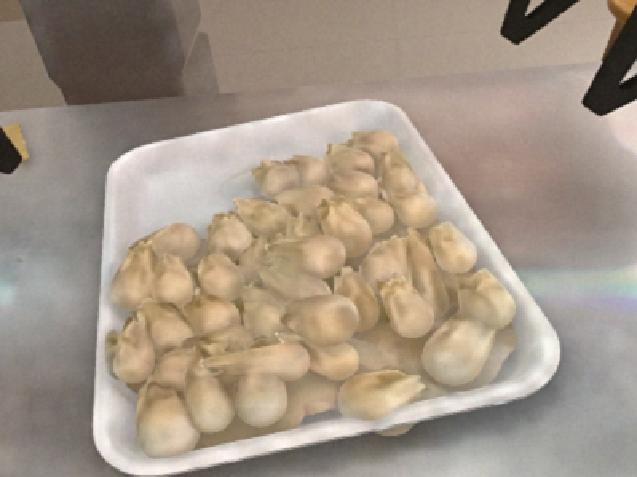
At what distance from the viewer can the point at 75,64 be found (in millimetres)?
780

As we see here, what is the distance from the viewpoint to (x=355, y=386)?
0.31 meters

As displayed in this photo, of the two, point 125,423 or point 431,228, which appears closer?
point 125,423

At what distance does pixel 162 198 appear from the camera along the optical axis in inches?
19.55

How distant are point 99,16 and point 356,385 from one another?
61.4 cm

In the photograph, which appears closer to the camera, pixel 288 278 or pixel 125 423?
pixel 125 423

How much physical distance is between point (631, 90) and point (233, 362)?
233 millimetres

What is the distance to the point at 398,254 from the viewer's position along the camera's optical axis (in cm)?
38.5

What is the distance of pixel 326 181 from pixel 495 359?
0.606ft

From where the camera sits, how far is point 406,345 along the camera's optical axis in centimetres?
35.1

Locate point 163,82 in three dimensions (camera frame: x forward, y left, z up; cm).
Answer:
(79.6, 19.9, 19.9)

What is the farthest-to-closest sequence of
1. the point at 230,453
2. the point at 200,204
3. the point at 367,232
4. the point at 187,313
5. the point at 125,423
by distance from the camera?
the point at 200,204 > the point at 367,232 > the point at 187,313 > the point at 125,423 > the point at 230,453

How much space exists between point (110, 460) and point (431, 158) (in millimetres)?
306

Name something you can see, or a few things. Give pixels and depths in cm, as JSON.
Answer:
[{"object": "dumpling", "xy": [259, 407], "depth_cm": 30.5}]

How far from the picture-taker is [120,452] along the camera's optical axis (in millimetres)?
302

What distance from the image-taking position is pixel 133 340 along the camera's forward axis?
34.2 centimetres

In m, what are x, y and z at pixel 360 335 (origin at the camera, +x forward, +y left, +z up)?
(0.359, -0.023, -0.057)

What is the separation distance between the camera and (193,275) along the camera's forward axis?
1.347ft
